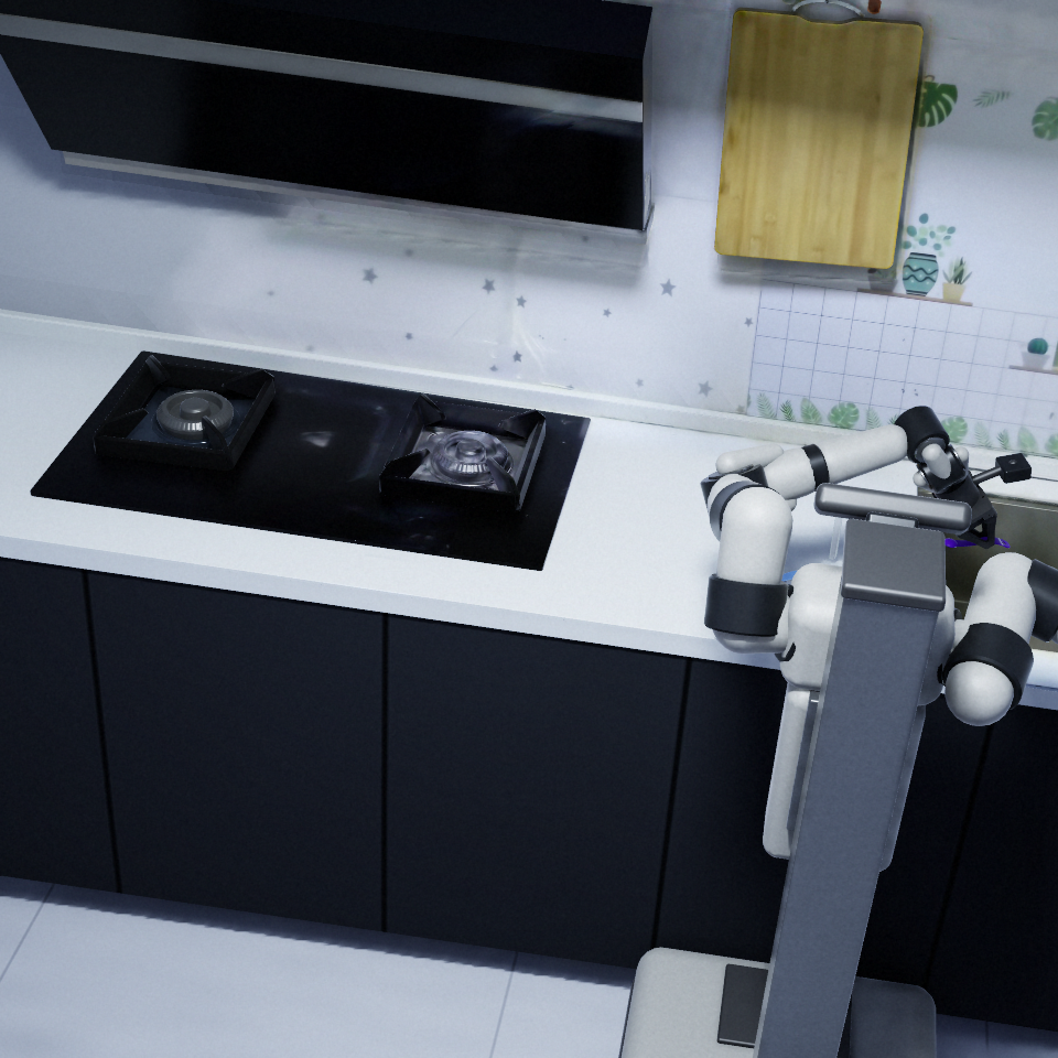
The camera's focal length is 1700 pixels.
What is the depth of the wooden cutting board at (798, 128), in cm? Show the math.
Physical span ≈ 27.0 cm
Edge pixels: (724, 122), (908, 139)
Span in the image = √((908 - 724)² + (139 - 122)²) = 185 px
Distance from the camera = focal length · physical span / span in the image = 1700 · 27.0 / 185 = 248.1 cm
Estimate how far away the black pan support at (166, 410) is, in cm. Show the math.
Physical span ≈ 21.9 cm
Edge pixels: (115, 404), (258, 422)
Span in the image = √((258 - 115)² + (422 - 404)²) = 144 px
Distance from the camera = focal length · physical span / span in the image = 1700 · 21.9 / 144 = 258.5 cm
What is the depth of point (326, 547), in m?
2.47
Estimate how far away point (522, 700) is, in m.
2.49
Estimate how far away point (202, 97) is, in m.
2.38
